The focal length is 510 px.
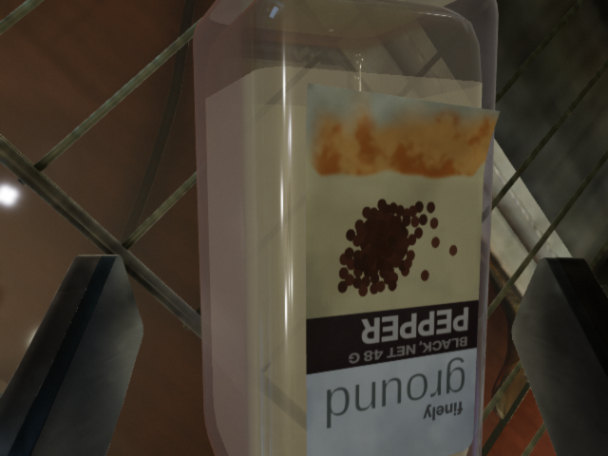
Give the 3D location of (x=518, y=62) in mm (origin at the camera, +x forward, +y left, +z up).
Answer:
(194, -81, 63)

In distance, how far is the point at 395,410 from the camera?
0.257ft

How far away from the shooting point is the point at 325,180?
0.229ft

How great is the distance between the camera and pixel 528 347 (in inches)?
3.57

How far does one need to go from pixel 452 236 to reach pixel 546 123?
5.90 inches

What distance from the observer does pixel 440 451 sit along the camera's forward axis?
8.3 centimetres

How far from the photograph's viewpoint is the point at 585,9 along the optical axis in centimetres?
20.7

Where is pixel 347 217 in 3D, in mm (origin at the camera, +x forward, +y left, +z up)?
(72, -6, 2)

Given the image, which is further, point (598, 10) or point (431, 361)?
point (598, 10)

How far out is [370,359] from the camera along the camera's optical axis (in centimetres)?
7.6

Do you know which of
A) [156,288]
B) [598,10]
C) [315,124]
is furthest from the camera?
[598,10]

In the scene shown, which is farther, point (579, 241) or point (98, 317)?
point (579, 241)

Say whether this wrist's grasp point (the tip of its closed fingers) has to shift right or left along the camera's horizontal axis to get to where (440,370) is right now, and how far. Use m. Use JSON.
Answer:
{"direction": "right", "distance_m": 0.018}

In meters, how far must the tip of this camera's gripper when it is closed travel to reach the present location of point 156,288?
0.03

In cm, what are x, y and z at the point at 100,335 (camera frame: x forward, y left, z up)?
(7.7, 3.1, -1.6)

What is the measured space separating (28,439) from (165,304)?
0.04 metres

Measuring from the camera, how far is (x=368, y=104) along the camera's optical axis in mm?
70

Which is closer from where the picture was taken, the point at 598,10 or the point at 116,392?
the point at 116,392

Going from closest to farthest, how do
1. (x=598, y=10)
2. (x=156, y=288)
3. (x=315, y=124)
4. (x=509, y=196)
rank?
(x=315, y=124) < (x=156, y=288) < (x=509, y=196) < (x=598, y=10)

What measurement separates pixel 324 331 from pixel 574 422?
1.55 inches

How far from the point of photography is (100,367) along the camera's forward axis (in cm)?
7.8

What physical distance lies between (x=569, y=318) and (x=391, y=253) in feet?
0.09

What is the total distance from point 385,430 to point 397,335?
15mm

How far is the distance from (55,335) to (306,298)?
3.6 centimetres

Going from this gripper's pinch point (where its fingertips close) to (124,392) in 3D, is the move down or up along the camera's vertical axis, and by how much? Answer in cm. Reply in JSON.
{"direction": "down", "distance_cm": 2.2}

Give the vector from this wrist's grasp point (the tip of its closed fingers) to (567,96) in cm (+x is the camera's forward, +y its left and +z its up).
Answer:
(10.7, -10.2, 6.0)

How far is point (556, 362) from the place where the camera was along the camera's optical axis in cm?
8.0
